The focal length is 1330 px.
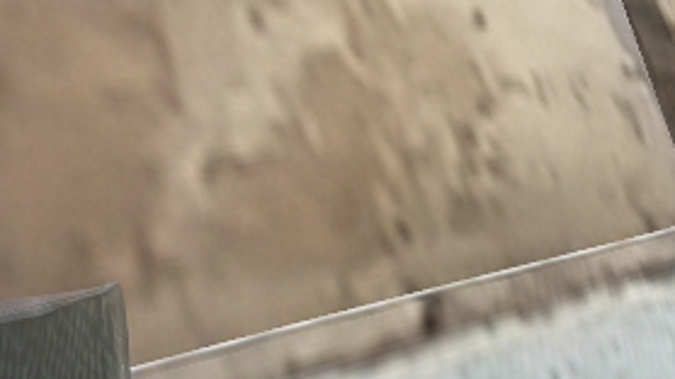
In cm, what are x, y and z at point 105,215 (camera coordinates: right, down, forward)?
(-4.7, 0.5, 27.5)

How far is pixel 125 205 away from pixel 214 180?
0.026 m

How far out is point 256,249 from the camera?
297mm

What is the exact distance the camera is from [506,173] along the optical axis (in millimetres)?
369

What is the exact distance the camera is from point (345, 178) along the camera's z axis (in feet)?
1.068

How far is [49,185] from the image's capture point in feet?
0.881

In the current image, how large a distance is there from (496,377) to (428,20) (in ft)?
0.351

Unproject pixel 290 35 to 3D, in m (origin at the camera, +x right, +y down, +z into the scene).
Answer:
(-0.012, -0.039, 0.333)

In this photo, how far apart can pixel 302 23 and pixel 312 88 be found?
0.019m

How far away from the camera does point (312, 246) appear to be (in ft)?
1.014

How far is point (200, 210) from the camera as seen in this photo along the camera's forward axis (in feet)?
0.956

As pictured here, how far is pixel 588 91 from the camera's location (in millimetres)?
414

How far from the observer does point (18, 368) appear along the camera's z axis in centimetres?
8.4

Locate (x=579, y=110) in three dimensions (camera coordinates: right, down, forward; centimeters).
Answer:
(7.4, -2.4, 40.5)

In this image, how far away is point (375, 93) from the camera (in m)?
0.345
